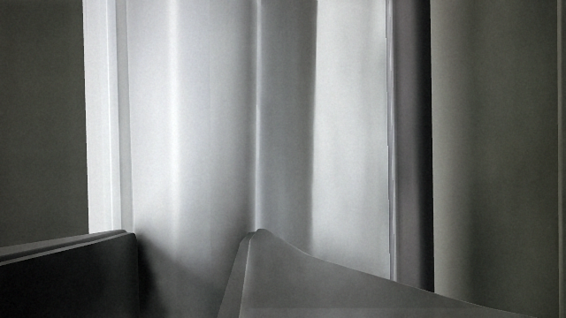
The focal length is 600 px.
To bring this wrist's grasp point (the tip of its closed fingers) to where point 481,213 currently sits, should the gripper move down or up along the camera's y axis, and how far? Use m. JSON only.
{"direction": "down", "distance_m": 0.042}

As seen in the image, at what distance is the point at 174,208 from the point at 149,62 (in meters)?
0.020

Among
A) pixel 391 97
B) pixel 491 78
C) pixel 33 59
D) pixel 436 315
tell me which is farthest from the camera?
pixel 491 78

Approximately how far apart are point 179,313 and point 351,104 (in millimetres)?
41

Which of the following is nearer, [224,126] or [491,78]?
[224,126]

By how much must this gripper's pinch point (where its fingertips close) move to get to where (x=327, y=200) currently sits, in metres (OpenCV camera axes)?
(0.021, -0.007, 0.011)

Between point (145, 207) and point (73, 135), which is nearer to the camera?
point (145, 207)

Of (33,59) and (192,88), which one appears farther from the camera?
(33,59)

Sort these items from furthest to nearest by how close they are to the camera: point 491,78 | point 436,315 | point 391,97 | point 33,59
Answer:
point 491,78
point 33,59
point 391,97
point 436,315

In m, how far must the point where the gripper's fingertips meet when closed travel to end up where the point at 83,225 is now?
0.354

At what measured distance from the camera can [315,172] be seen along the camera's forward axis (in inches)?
4.10

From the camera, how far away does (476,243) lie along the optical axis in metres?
0.616

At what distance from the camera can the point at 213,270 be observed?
84mm

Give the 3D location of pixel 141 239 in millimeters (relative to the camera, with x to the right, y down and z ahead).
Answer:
(-20, 12, 86)

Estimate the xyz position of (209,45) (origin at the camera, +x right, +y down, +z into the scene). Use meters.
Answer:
(-0.010, -0.015, 0.080)

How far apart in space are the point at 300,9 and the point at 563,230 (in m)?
0.662

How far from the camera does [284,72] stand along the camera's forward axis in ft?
0.372

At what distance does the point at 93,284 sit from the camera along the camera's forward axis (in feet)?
0.222

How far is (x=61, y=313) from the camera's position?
2.33 inches

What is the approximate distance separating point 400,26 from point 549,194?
66.7 cm

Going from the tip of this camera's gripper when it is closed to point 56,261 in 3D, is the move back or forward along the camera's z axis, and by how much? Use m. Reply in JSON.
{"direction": "back", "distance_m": 0.032}

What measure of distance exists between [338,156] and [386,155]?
0.013 metres

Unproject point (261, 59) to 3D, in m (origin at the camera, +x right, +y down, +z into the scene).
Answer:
(-0.004, -0.020, 0.122)

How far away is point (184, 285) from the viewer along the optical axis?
0.084 meters

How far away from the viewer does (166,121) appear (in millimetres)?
81

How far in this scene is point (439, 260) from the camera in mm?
590
